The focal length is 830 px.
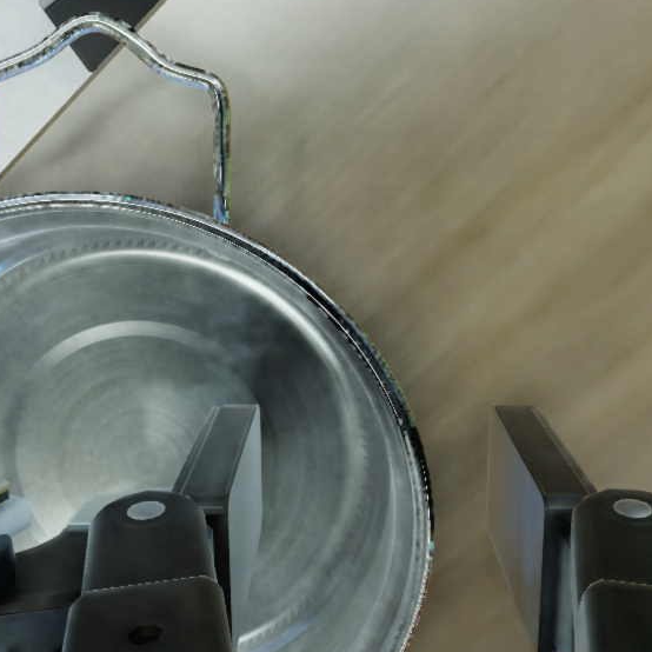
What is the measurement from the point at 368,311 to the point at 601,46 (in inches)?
2.29

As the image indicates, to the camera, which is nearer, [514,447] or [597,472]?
[514,447]

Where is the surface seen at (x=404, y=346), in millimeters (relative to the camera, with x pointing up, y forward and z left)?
(-4, 148, -14)

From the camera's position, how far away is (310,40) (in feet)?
0.45

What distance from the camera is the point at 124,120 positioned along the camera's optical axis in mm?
142

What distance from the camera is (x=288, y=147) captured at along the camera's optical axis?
142mm

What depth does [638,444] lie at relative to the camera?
15.0 cm

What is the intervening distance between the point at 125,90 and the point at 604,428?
102mm

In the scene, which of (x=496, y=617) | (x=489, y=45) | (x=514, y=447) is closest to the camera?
(x=514, y=447)

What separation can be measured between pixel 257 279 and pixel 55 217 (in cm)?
3.7

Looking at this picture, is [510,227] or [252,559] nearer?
[252,559]

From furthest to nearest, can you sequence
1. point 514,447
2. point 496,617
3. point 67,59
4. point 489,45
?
point 67,59
point 496,617
point 489,45
point 514,447

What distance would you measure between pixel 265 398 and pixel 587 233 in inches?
2.49

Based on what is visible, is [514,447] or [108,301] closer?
[514,447]

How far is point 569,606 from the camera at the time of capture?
0.09 metres

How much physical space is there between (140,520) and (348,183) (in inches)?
2.97

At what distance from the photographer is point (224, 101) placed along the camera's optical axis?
0.383 feet

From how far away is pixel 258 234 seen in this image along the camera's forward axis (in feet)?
0.47

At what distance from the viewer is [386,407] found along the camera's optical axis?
0.12 meters

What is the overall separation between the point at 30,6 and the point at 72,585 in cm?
85.8

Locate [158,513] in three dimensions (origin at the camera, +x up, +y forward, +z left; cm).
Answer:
(-2.0, 8.7, 1.8)

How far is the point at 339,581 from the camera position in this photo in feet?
0.51

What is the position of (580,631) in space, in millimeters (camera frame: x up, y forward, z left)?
(-25, 67, -21)
